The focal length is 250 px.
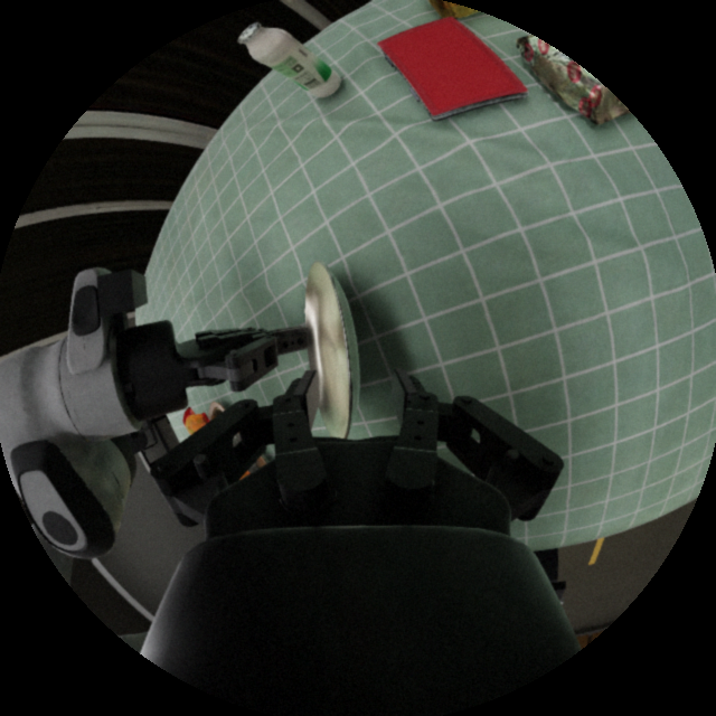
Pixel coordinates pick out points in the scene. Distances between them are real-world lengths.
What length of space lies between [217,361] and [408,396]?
134 mm

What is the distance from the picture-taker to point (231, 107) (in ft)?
1.056

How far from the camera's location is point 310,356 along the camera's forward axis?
25.7cm

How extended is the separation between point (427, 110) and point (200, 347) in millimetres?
257

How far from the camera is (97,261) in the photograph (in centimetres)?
53.4

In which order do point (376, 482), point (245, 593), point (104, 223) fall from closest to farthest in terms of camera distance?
point (245, 593), point (376, 482), point (104, 223)

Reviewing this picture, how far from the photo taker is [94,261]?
20.48 inches

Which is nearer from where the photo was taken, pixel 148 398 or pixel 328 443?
pixel 328 443

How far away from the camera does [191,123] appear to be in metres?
0.281

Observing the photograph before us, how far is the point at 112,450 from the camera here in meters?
0.156

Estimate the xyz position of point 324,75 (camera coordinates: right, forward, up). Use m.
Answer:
(-0.031, 0.127, 0.262)

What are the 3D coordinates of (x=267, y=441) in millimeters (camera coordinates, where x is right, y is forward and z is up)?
(-41, 106, -38)

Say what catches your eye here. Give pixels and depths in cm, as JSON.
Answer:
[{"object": "white bottle", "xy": [327, 82], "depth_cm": 13.6}, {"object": "shallow silver dish", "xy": [340, 397], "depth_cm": 20.6}]

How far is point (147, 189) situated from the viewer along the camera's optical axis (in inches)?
18.78

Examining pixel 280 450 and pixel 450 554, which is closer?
pixel 450 554

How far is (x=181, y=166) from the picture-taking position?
0.425 meters

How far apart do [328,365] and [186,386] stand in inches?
4.99

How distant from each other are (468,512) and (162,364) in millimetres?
185
